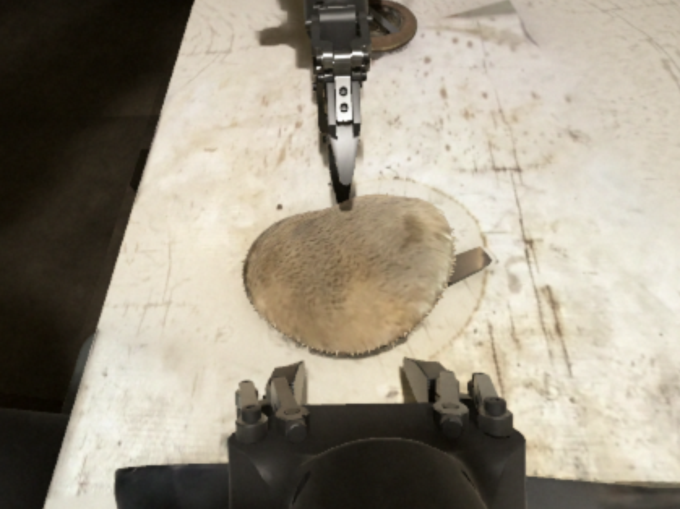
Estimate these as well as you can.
Q: Aligning with the spot at <323, 297>. Lateral correction? Vertical correction? (Unit: centimeters) Answer in a sentence.
A: For a straight-on approach to the spot at <323, 297>, shift the end effector 1.9 centimeters left and 4.0 centimeters up.
Q: Where is the spot at <322, 325> vertically relative to where my hand is pointing, in the wrist camera image? (Unit: centimeters) Answer in a sentence.
A: To bring the jaws onto the spot at <322, 325> vertically in the wrist view, the gripper should travel 2.3 centimeters up.
Q: Compute the distance from the fingertips to the spot at <346, 289>. (Unit: centimeters) Answer in a sentence.
A: The straight-line distance between the gripper tips and the spot at <346, 289> is 4.9 centimeters.
Q: Need depth of the spot at <322, 325> from the camera. (Unit: centimeters) Use a full sentence.
A: The camera's distance to the spot at <322, 325> comes out to 23.9 centimeters.
Q: would 3 centimeters of forward travel leave the gripper short of the spot at <323, 297>
A: no
Q: Sideways adjustment for the spot at <322, 325>? (Unit: centimeters) Answer in a sentence.
A: Seen from the wrist camera, the spot at <322, 325> is offset from the fingertips by 2.0 centimeters left.
